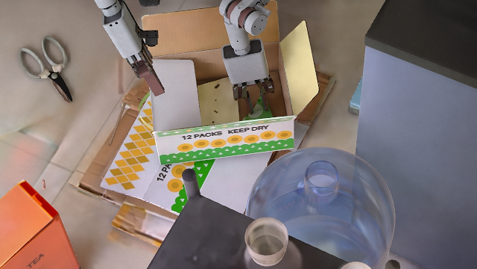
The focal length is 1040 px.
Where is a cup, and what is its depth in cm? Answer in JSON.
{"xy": [269, 235], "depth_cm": 176.9}
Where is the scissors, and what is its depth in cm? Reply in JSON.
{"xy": [54, 77], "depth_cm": 247.0}
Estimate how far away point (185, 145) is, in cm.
221.6
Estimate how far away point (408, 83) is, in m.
1.686
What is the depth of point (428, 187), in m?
1.917
